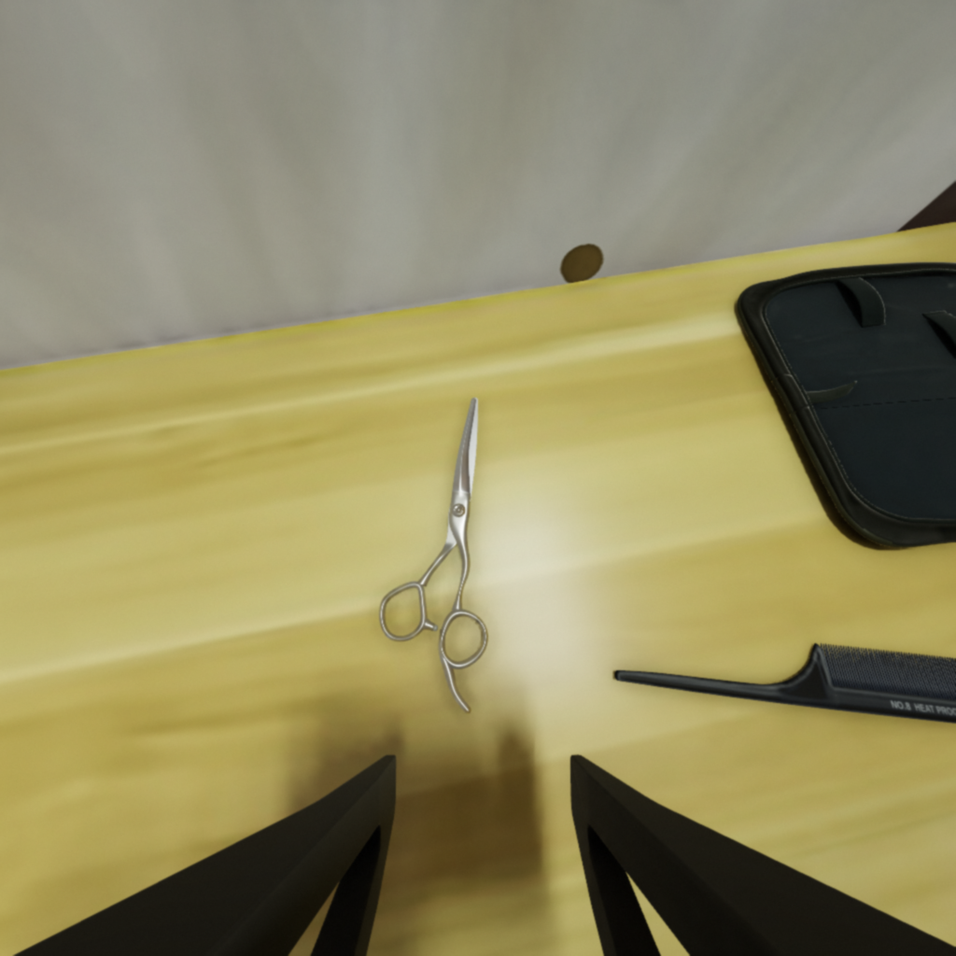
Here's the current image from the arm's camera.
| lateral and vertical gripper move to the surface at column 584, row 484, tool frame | 0.06 m to the right; 0.08 m up |
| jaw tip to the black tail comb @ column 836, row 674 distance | 0.19 m |
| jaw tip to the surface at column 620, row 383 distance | 0.22 m |
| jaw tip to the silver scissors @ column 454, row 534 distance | 0.11 m |
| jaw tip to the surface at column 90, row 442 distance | 0.29 m |
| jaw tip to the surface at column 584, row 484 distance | 0.15 m |
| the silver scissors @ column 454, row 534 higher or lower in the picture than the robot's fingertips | higher |
